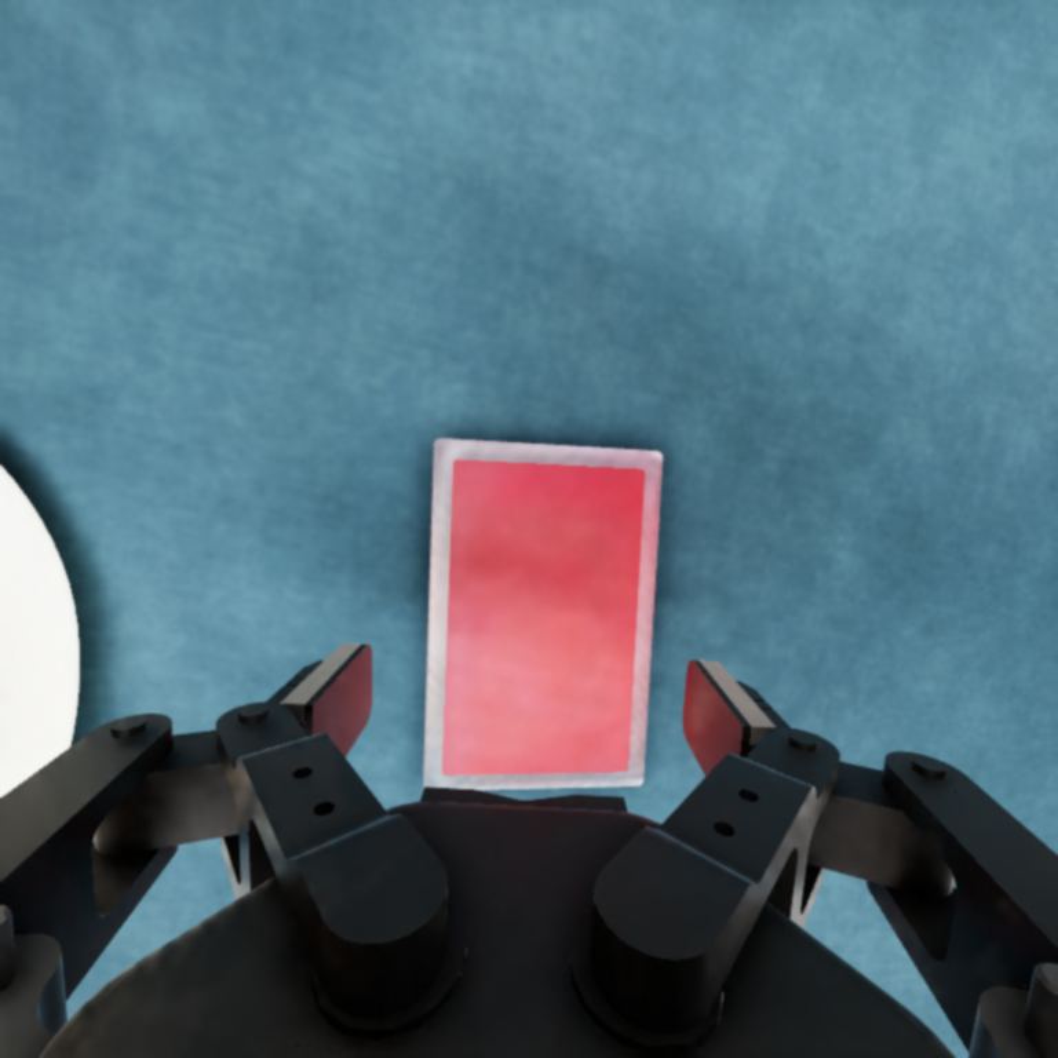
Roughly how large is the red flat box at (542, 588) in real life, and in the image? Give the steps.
Real size ≈ 12.6 cm
Opposite edges: (535, 789), (548, 445)
Size in the image = √((548 - 535)² + (789 - 445)²) = 344 px
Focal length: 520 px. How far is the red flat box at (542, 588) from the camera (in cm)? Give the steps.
Distance from the camera = focal length × real size / size in the image = 520 × 12.6 / 344 = 19.0 cm
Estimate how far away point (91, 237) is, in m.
0.159
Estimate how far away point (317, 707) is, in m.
0.105
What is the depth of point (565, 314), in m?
0.180
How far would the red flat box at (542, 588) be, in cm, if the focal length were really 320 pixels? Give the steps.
Distance from the camera = focal length × real size / size in the image = 320 × 12.6 / 344 = 11.7 cm
